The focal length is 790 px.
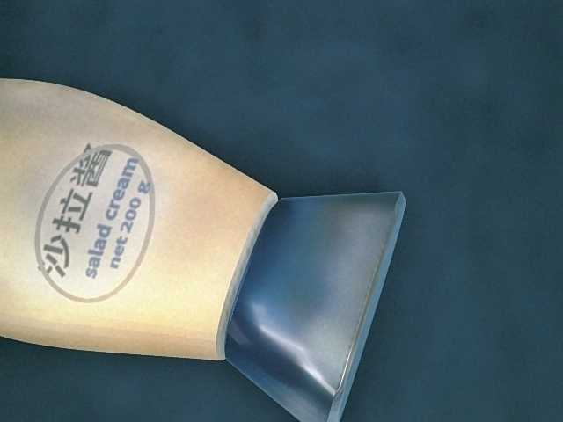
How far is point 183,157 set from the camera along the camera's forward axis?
22.1cm

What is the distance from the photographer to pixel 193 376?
0.23 metres

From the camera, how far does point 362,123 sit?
0.26m

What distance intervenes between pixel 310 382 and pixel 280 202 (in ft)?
0.17

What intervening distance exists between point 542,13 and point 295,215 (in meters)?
0.12

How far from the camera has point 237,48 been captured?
10.75 inches

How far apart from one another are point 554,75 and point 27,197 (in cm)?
16.9

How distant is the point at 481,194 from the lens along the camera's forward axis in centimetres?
24.7

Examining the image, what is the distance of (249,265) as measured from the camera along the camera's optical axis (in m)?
0.21

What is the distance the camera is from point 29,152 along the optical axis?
0.22 metres

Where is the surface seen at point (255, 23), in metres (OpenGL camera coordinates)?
(-0.009, 0.066, -0.276)

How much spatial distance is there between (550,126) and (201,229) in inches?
4.72

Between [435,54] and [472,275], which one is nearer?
[472,275]

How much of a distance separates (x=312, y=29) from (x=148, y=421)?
14.0cm

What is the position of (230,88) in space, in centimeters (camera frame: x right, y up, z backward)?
(-1.7, 4.2, -26.8)

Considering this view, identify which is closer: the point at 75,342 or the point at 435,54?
the point at 75,342

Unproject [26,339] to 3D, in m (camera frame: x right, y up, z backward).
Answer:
(-0.071, -0.036, -0.220)

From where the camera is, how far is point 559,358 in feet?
0.75

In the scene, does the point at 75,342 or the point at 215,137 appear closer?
the point at 75,342

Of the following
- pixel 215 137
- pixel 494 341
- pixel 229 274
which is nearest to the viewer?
pixel 229 274

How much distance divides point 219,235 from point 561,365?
0.10 metres

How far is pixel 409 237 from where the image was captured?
244mm

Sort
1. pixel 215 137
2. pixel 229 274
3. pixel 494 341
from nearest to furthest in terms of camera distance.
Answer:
pixel 229 274 < pixel 494 341 < pixel 215 137
